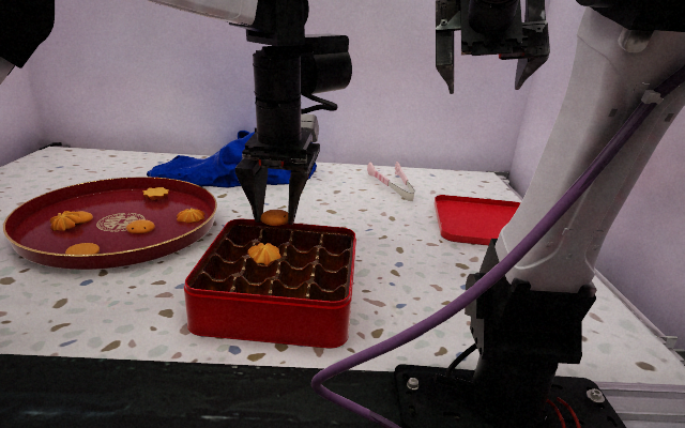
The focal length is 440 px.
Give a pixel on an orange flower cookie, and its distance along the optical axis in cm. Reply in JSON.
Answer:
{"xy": [267, 251], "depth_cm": 55.5}

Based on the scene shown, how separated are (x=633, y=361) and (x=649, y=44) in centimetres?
40.6

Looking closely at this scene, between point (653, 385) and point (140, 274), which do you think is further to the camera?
point (140, 274)

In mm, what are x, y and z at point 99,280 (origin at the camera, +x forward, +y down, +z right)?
(568, 87, -316)

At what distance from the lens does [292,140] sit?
55.5 centimetres

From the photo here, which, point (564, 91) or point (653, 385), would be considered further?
point (564, 91)

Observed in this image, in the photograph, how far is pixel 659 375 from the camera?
1.558 feet

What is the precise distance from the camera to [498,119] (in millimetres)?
1083

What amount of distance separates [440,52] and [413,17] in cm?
46.1

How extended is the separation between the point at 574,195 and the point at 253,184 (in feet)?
1.294

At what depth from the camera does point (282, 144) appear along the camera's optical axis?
0.550 metres

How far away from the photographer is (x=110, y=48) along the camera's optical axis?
101.0cm

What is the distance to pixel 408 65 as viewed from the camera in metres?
1.031

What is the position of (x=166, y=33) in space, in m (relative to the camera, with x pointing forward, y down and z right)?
(0.998, -0.411, -0.401)

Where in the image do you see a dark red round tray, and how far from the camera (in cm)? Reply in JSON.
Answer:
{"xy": [104, 200], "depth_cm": 78.5}

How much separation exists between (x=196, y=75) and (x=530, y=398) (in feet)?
3.169

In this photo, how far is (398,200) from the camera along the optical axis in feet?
2.916

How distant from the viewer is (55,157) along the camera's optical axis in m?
0.994

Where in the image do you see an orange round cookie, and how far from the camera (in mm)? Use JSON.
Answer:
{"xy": [274, 215], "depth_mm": 582}

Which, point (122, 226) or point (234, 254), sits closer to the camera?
point (234, 254)

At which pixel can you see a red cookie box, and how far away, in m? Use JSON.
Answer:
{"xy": [284, 326], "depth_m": 0.471}
